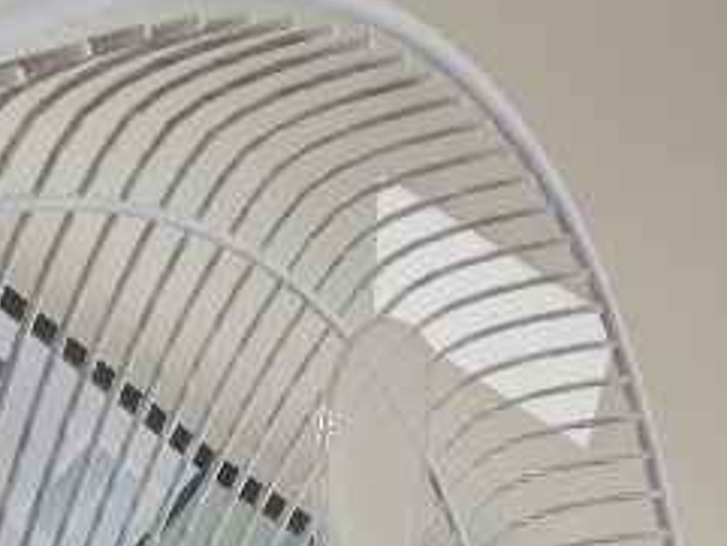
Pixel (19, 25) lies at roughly 15 cm from the camera.
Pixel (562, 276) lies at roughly 31 cm from the camera.
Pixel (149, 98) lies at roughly 22 cm from the camera.
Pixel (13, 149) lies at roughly 21 cm from the camera.
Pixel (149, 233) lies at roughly 24 cm from the camera.
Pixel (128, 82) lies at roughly 21 cm from the camera.
